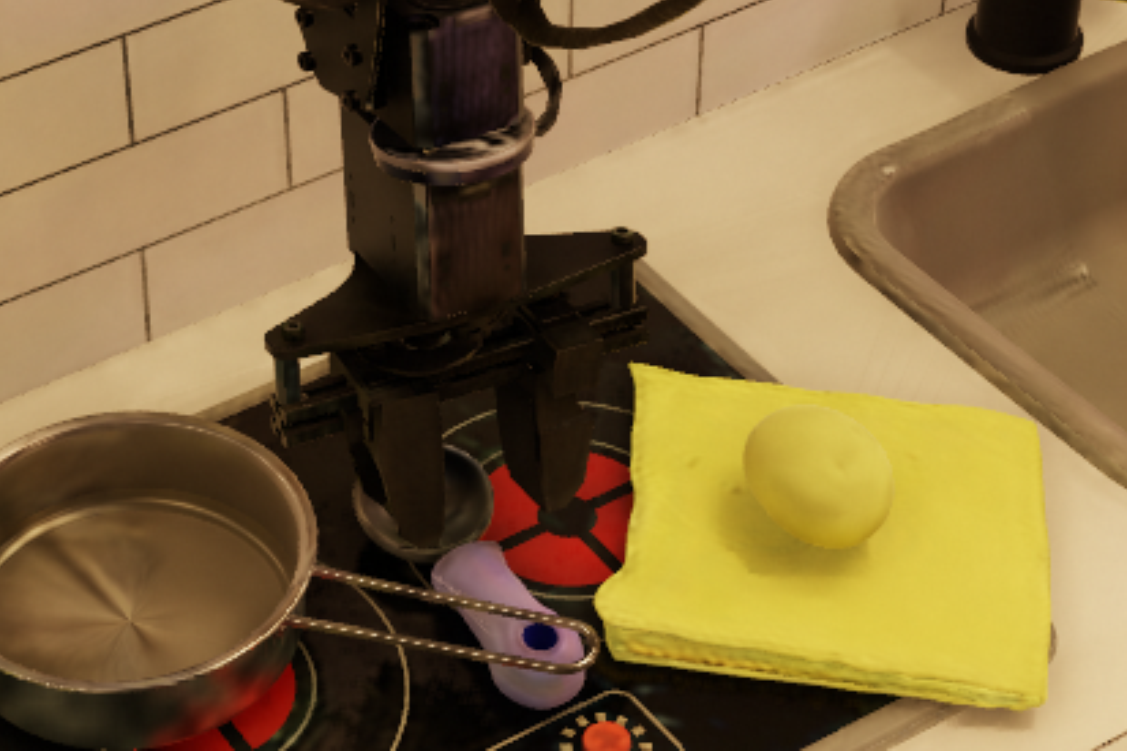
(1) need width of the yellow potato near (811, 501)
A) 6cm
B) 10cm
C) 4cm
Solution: C
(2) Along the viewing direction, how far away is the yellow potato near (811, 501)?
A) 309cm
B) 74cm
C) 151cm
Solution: B
